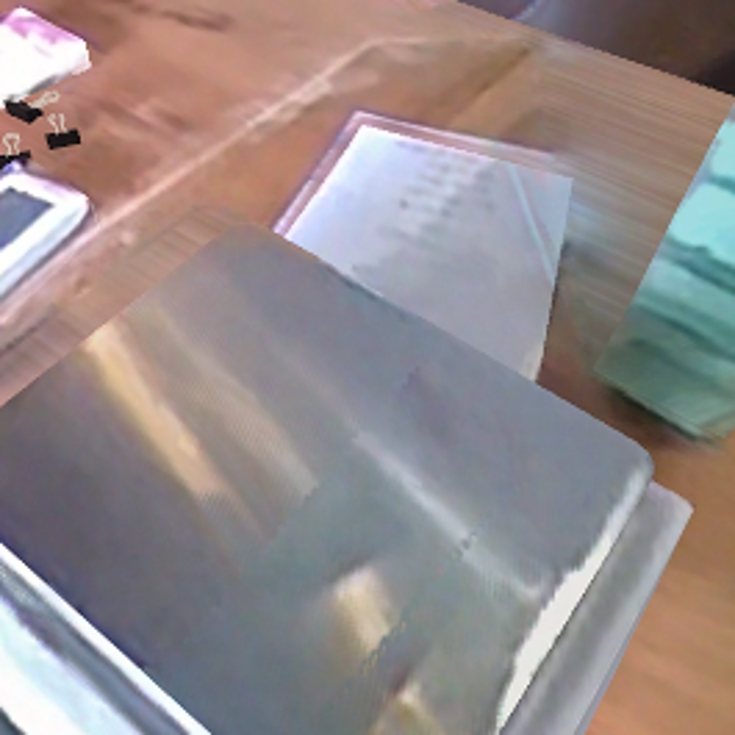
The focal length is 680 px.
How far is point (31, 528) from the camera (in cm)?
19.8
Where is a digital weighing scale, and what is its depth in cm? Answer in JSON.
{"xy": [373, 672], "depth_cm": 17.7}
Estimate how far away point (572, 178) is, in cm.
39.8
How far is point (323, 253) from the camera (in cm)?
35.5
